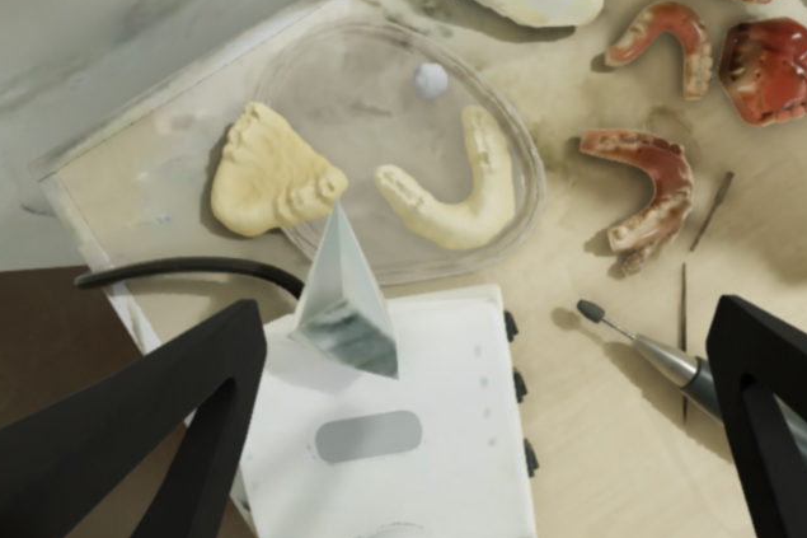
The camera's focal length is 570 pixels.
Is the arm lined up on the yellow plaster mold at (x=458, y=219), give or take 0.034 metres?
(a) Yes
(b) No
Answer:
(b) No
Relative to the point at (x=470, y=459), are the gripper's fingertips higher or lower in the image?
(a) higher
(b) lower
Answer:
(a) higher
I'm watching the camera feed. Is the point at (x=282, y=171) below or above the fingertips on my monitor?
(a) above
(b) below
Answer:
(a) above
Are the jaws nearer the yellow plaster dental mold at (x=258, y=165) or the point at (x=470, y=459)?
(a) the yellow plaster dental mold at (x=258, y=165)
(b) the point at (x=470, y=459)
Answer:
(b) the point at (x=470, y=459)
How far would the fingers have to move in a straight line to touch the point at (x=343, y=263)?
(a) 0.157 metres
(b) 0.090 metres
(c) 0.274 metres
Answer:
(b) 0.090 metres
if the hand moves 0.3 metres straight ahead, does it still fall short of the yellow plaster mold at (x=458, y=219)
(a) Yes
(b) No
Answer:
(b) No
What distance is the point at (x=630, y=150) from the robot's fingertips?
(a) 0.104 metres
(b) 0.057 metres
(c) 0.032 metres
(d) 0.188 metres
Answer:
(d) 0.188 metres
